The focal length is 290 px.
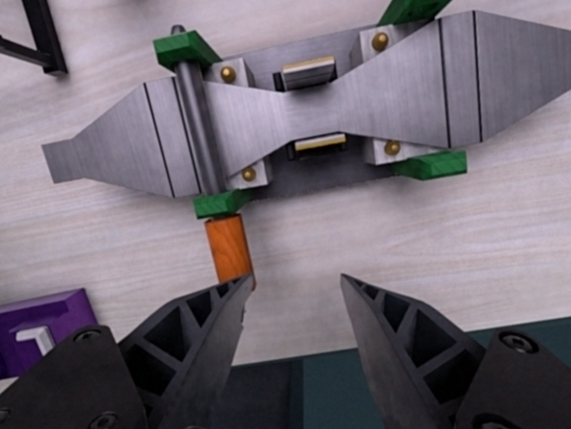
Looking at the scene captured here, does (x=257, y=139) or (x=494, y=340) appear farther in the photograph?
(x=257, y=139)

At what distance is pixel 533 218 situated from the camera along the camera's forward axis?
0.18 metres

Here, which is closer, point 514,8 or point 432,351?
point 432,351

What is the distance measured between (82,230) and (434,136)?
22.7 centimetres

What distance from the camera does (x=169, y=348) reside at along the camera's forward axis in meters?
0.08

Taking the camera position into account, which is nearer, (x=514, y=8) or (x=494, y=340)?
(x=494, y=340)

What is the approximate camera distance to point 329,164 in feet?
0.56

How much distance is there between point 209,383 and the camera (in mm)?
69

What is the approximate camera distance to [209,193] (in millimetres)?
133

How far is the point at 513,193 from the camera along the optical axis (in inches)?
7.07

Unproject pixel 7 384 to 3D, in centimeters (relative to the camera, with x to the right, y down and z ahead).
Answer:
(-22.3, 13.6, 23.6)

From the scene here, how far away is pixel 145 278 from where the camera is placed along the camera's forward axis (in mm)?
207

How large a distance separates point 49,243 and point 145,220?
7.4cm

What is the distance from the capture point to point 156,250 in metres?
0.20

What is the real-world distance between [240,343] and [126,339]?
16.4 centimetres

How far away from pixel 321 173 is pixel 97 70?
15.4cm

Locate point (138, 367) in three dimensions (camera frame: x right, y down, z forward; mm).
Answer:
(-33, 35, 67)
